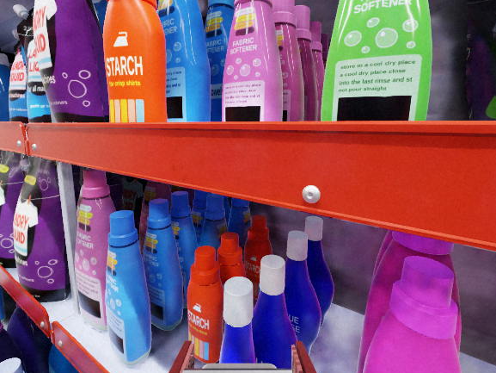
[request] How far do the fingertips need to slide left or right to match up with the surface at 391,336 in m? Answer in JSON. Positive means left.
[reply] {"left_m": -0.129}
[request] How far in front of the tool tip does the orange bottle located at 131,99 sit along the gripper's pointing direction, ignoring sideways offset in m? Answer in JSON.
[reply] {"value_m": 0.054}
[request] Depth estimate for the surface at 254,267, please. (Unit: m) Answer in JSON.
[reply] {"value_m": 0.458}
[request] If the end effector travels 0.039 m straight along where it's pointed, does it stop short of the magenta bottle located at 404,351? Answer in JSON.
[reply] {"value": true}
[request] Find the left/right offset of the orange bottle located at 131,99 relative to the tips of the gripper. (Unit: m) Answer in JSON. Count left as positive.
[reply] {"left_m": 0.103}
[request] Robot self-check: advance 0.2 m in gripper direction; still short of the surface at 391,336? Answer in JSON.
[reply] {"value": false}
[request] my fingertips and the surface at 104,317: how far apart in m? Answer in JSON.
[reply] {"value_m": 0.356}
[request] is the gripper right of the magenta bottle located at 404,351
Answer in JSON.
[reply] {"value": false}
